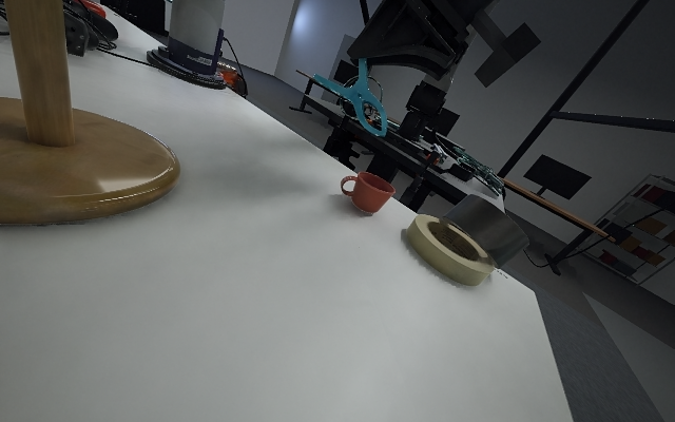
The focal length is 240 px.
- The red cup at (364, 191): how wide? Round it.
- ~6 cm
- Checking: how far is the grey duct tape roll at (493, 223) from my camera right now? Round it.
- ~31 cm
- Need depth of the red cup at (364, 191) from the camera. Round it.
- ~33 cm
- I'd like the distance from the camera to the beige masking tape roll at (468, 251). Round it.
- ~35 cm
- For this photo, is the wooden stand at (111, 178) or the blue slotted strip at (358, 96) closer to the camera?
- The wooden stand
